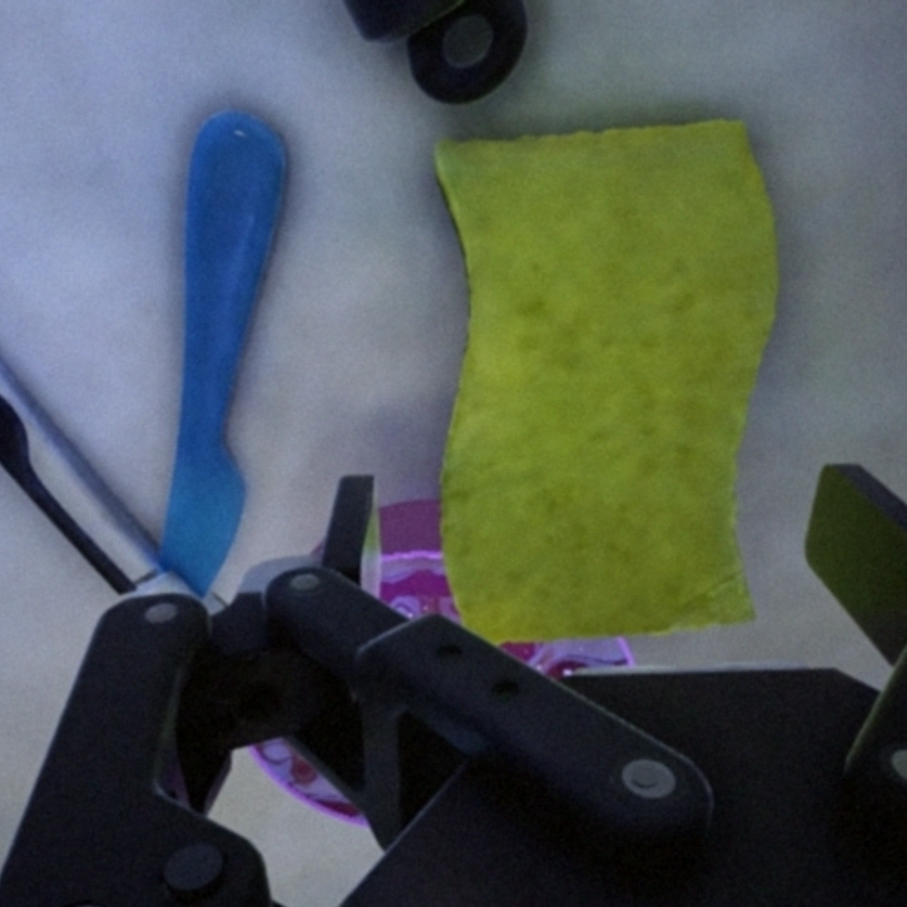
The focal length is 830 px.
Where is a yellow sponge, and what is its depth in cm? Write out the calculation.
Pixel: (623, 415)
Opposite edges: (605, 131), (613, 638)
Apparent span = sqrt((613 - 605)^2 + (638 - 131)^2) = 507 px
Actual span: about 11.4 cm
Depth = focal length * actual span / apparent span = 830 * 11.4 / 507 = 18.7 cm
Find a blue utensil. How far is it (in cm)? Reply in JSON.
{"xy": [227, 225], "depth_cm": 20.6}
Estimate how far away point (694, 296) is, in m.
0.186
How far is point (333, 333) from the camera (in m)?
0.231
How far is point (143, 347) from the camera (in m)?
0.233
